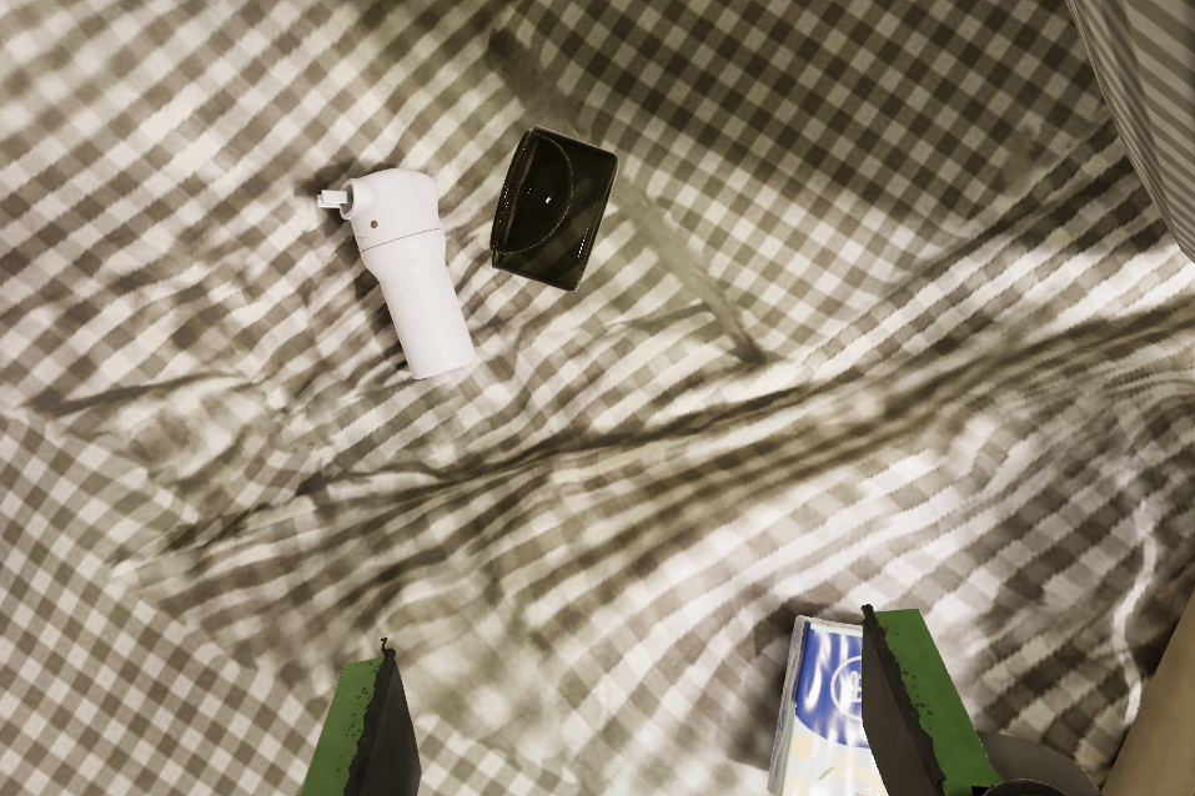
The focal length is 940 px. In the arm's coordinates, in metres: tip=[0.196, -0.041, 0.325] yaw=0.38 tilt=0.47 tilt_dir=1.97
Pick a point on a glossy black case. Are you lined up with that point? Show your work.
Glossy black case: at (557, 240)
Going straight down, the gripper lands at: (639, 529)
Offset right in the image ≈ -0.028 m
Offset up in the image ≈ 0.145 m
Image right, in the arm's axes = (cos(yaw), sin(yaw)) = (cos(0.38), sin(0.38)) = (0.929, 0.371)
Image up, in the arm's axes = (-sin(yaw), cos(yaw)) = (-0.371, 0.929)
Move = offset right × image right + offset up × image up = -0.028 × (0.929, 0.371) + 0.145 × (-0.371, 0.929) = (-0.080, 0.124) m
Target = tip + move = (0.196, -0.041) + (-0.080, 0.124) = (0.116, 0.083) m
Distance to move = √((-0.080)² + 0.124²) = 0.148 m
Lined up (within 0.02 m)? 0.148 ≥ 0.02, so no
